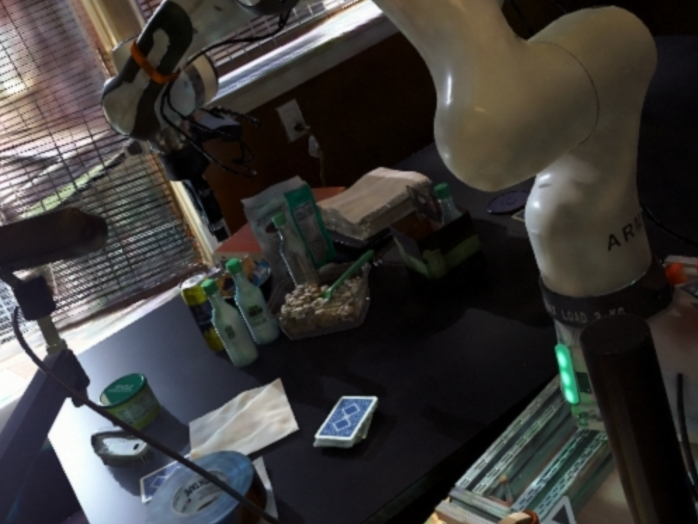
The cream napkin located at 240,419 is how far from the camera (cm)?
127.9 centimetres or so.
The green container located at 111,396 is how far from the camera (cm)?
138.2 centimetres or so.
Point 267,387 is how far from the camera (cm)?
134.1 centimetres or so.
